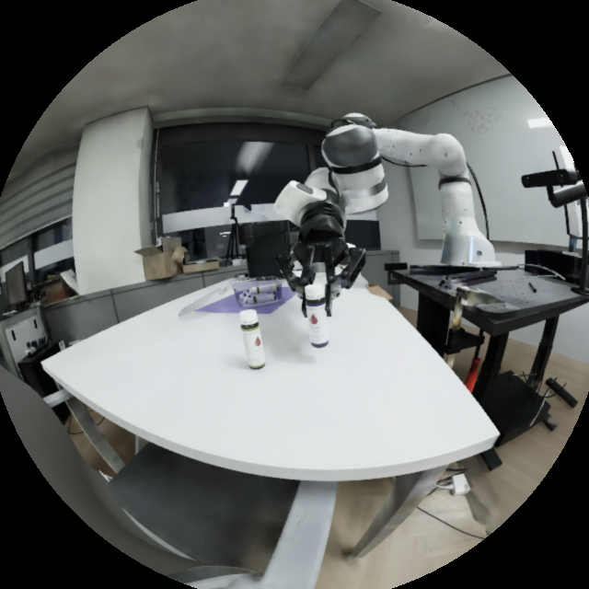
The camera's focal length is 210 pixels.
1. Compute the depth of the white cylinder at pixel (251,355) in camera coordinates.
Options: 26.1 cm | 16.4 cm | 10.3 cm | 6.5 cm
26.1 cm
2. Find the real distance, not the image one, between the flat carton at pixel (196,264) and the spot at (220,365).
Options: 80.0 cm | 163.2 cm
163.2 cm
3. Please tell me whether the spot at (202,393) or the clear container at pixel (250,294) is farther from the camera.
Options: the spot at (202,393) | the clear container at pixel (250,294)
the clear container at pixel (250,294)
4. depth check: the flat carton at pixel (196,264) vs the white bottle at pixel (317,324), which is farther
Options: the white bottle | the flat carton
the flat carton
5. what is distance between the spot at (202,393) and the open carton at pixel (166,257)
Options: 109.6 cm | 166.8 cm
166.8 cm
6. Could you estimate how far the open carton at pixel (166,257) is from the camera?
Options: 152.3 cm | 327.6 cm
152.3 cm
7. Need depth of the spot at (118,254) from the camera.
Options: 203.9 cm | 140.8 cm
140.8 cm
